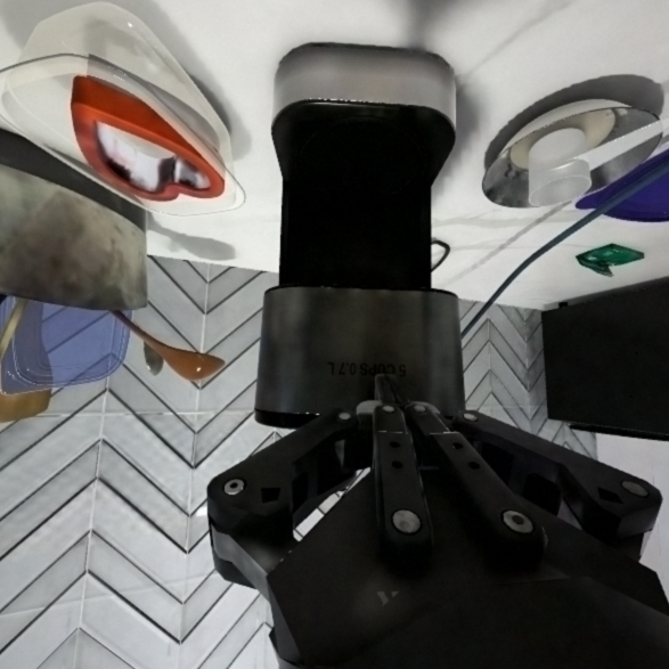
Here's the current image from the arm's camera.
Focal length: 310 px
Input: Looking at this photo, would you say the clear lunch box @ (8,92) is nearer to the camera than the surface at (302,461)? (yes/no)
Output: No.
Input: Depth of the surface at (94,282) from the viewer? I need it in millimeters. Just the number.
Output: 341
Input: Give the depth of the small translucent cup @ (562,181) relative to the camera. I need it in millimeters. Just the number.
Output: 302
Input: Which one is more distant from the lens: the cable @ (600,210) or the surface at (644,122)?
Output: cable @ (600,210)
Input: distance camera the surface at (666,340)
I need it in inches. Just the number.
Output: 24.1
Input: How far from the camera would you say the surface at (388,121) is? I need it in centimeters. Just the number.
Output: 21.9
